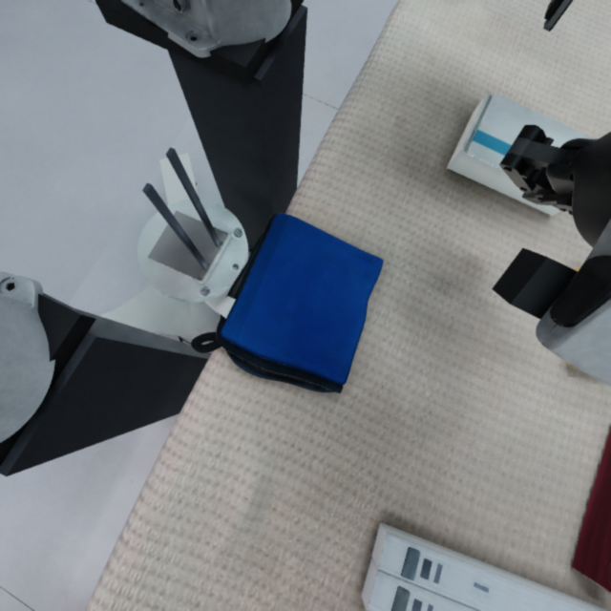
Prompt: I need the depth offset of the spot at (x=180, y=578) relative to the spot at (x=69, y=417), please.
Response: -2.3 inches

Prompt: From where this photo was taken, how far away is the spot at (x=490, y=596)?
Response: 10.1 inches

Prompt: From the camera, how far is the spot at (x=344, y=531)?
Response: 11.1 inches

